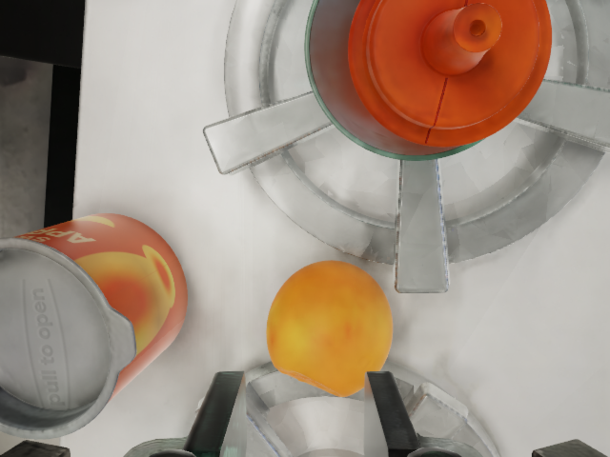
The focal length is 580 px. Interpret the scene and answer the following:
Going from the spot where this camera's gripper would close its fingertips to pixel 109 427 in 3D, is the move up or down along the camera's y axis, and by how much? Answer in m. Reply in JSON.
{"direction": "down", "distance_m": 0.041}

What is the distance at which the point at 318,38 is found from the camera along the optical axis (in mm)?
132

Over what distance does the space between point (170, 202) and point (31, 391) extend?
3.23 inches

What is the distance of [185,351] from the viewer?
0.768 ft

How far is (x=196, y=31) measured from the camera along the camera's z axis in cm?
21.1

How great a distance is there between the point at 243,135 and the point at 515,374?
131mm

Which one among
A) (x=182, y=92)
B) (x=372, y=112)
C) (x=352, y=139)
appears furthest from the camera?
(x=182, y=92)

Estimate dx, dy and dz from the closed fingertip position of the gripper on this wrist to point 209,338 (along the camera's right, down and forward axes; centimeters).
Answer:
(-3.8, 0.0, 9.0)

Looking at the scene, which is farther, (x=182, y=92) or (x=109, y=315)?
(x=182, y=92)

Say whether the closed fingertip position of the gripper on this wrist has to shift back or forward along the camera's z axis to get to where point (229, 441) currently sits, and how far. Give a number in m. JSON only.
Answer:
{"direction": "back", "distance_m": 0.027}

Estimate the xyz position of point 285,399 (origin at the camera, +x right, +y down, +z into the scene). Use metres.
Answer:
(-0.007, 0.064, 0.218)

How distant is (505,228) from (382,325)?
2.08 inches

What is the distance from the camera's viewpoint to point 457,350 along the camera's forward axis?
21.5 centimetres

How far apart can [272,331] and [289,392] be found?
4.0 centimetres

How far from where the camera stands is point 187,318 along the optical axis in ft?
0.76

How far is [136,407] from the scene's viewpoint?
0.796ft

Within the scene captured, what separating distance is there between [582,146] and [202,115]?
0.13 metres

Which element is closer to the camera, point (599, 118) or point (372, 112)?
point (372, 112)

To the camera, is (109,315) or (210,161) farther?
(210,161)

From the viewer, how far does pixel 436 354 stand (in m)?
0.22

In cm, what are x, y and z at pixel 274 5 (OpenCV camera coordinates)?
(-1.0, -7.5, 19.4)

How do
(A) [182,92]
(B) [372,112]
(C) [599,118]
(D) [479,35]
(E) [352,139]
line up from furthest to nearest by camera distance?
1. (A) [182,92]
2. (C) [599,118]
3. (E) [352,139]
4. (B) [372,112]
5. (D) [479,35]

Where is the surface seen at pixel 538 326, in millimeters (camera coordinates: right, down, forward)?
(84, 35, 208)

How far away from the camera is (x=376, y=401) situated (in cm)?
12.2

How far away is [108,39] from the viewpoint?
21.7 cm

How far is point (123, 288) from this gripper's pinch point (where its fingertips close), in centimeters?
7.6

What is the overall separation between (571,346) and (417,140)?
0.14 metres
